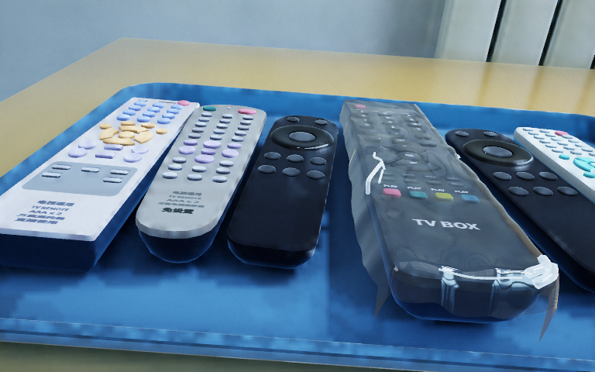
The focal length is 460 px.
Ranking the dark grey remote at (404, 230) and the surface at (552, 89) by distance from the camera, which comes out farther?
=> surface at (552, 89)
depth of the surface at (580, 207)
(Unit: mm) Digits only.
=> 216
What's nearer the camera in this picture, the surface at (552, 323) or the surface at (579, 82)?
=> surface at (552, 323)
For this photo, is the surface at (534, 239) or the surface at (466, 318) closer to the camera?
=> surface at (466, 318)
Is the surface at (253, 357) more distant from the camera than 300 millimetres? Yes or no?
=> No
